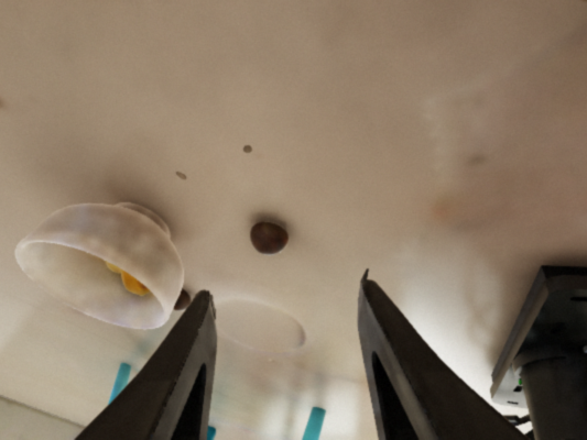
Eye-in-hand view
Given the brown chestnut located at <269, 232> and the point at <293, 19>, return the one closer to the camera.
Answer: the point at <293, 19>
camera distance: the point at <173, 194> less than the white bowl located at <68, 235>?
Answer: no
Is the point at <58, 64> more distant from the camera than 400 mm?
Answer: no
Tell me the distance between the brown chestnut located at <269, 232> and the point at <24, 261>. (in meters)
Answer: ~0.177 m
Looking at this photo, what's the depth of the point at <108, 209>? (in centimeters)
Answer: ~22.9 cm
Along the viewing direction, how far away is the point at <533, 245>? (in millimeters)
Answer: ~216 mm
